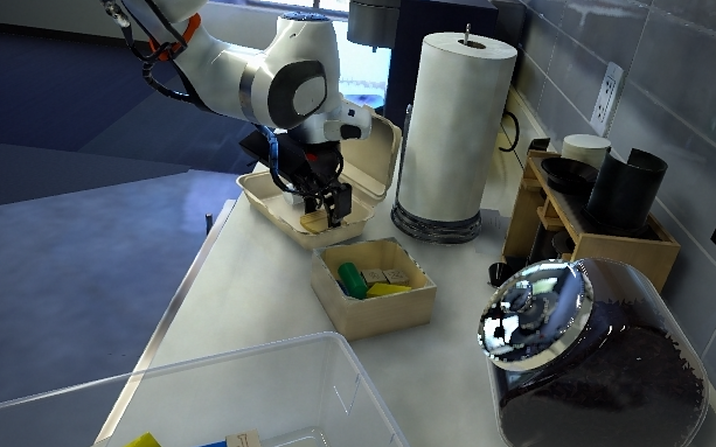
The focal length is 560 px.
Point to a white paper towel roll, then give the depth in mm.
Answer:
[461,78], 806 mm

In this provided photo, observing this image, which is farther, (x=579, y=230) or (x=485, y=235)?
(x=485, y=235)

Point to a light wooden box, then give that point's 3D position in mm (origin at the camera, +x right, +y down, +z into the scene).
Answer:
[388, 319], at (40, 125, 728)

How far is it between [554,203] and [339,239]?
35.8cm

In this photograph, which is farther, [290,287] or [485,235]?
[485,235]

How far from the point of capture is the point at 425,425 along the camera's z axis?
24.28 inches

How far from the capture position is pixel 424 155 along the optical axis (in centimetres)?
88.9

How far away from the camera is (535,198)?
2.828 feet

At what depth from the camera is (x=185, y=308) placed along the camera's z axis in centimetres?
74.9

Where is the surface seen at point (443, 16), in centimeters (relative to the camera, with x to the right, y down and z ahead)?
(19.0, -45.9, 122.4)

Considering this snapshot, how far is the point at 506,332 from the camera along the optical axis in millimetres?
552

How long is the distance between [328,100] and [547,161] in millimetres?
318

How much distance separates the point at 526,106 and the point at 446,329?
2.627 ft

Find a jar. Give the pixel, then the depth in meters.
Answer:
(612, 432), 0.519 meters

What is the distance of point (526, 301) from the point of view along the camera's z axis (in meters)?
0.535

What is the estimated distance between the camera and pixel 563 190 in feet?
2.361

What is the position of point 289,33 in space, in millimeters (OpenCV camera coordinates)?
(-89, -248, 728)

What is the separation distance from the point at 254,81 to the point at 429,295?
1.168ft

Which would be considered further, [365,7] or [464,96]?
[365,7]

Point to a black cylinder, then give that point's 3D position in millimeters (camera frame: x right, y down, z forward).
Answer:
(627, 216), at (307, -8, 622)

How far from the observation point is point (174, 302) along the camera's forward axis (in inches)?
33.14
